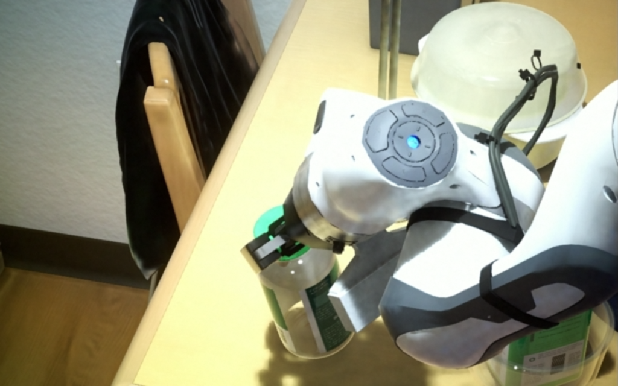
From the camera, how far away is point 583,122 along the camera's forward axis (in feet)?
3.12

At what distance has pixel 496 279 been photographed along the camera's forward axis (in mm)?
1014

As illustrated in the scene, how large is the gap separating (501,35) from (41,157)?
112.6cm

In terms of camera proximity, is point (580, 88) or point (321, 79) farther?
point (321, 79)

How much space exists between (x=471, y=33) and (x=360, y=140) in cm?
63.7

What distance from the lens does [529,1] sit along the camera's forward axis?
2.00 m

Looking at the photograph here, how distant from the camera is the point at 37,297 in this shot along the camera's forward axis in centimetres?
268.5

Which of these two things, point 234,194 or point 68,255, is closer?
point 234,194

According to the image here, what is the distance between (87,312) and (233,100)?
821 millimetres

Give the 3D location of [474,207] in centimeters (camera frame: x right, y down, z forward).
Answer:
(12.6, 1.1, 111.3)

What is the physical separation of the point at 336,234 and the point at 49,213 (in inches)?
60.35

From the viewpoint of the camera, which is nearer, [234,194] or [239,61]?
[234,194]

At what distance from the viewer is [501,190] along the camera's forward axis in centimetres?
110.4

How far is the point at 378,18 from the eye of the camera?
187.7 cm

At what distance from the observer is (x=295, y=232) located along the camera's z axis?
1.27m

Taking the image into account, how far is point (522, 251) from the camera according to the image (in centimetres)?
99.2

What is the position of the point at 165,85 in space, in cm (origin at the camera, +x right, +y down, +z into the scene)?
(-16.7, -12.4, 169.5)
